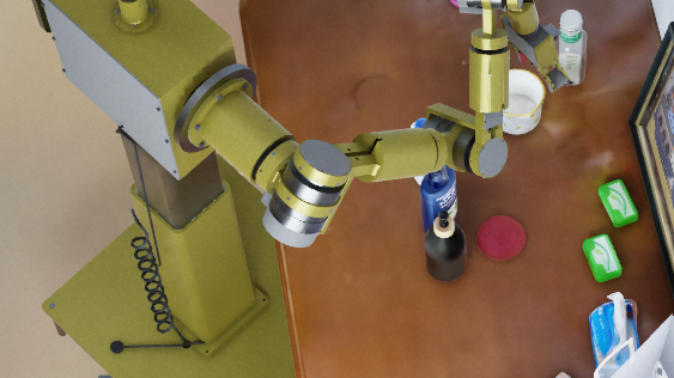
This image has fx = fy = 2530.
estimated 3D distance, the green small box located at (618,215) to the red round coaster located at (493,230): 0.23 m.
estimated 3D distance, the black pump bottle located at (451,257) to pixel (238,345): 0.74 m.
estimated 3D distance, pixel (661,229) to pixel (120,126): 1.03 m.
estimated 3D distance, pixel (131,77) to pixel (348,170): 0.39 m.
